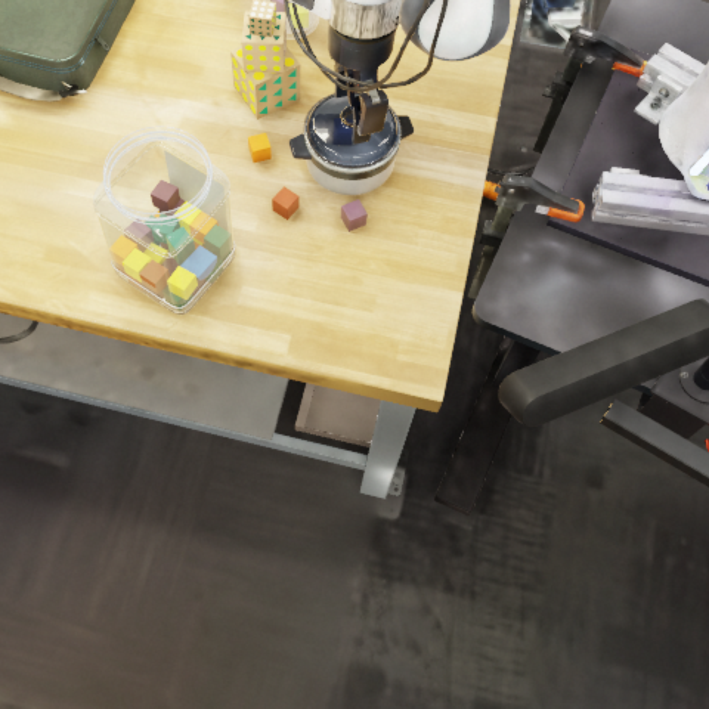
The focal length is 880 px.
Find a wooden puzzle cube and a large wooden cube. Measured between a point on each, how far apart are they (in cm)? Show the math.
Wooden puzzle cube: pixel (262, 49), depth ≈ 113.2 cm
Large wooden cube: pixel (265, 102), depth ≈ 120.2 cm
Difference in the image plane ≈ 4.8 cm
Depth difference = 120.2 - 113.2 = 7.0 cm
Distance = √(difference in the image plane² + depth difference²) = √(4.8² + 7.0²) = 8.5 cm
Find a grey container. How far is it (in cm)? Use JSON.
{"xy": [299, 145], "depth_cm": 113.7}
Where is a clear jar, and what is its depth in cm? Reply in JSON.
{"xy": [149, 238], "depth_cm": 95.9}
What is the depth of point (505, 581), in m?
1.68
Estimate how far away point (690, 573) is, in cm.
167.5
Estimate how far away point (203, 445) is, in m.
1.81
